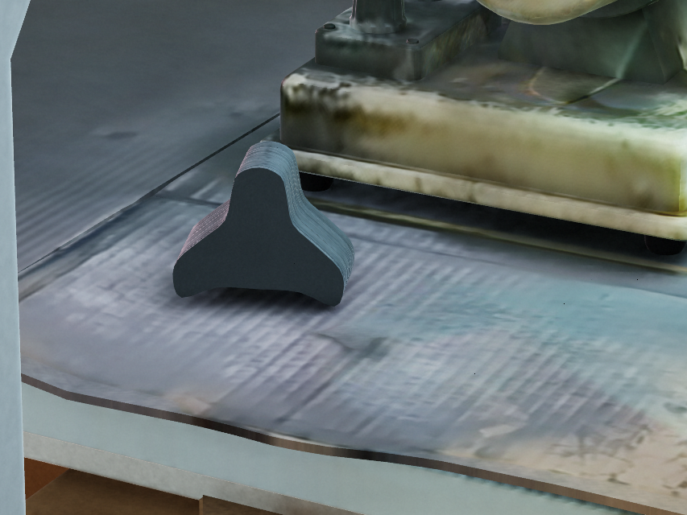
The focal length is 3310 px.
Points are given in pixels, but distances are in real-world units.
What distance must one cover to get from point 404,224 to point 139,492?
7.02 inches

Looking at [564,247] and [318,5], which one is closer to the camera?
[564,247]

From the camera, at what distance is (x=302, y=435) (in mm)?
1335

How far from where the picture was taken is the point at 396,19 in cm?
155.8

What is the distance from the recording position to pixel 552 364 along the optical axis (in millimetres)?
1389

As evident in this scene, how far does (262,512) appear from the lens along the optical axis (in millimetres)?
1399

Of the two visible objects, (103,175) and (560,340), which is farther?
(103,175)

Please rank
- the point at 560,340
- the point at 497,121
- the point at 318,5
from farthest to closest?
the point at 318,5, the point at 497,121, the point at 560,340

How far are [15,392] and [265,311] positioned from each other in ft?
1.35

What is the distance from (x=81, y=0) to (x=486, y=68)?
0.35 m

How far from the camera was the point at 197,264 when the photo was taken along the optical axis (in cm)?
144.9

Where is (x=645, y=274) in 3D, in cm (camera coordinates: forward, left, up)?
(148.2, -13.5, -0.8)

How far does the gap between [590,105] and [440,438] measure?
0.812 feet

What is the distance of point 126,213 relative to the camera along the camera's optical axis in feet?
5.07

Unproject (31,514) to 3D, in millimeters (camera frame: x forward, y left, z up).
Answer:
(1463, 138, -114)

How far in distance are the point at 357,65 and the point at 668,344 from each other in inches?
9.34

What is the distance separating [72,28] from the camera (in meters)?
1.79

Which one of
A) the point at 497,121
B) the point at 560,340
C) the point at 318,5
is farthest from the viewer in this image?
the point at 318,5

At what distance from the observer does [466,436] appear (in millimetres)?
1329

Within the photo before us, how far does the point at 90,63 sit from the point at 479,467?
50.8 cm

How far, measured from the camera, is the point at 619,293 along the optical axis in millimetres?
1462

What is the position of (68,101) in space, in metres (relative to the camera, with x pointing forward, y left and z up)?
(1.682, 0.140, 0.079)

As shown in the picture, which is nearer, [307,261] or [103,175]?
[307,261]
